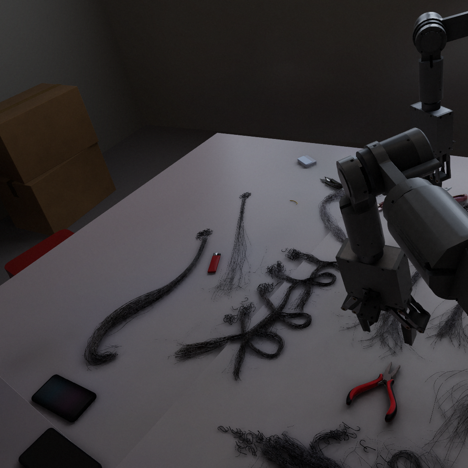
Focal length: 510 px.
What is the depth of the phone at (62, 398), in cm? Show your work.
True span ≈ 7.5 cm
Edge pixels: (54, 413), (72, 382)
Span in the image = sqrt((72 - 54)^2 + (413 - 382)^2) = 36 px
Distance = focal length * true span / span in the image = 510 * 7.5 / 36 = 106.2 cm
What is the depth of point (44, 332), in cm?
124.2
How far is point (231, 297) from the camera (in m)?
1.20
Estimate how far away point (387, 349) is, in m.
0.97
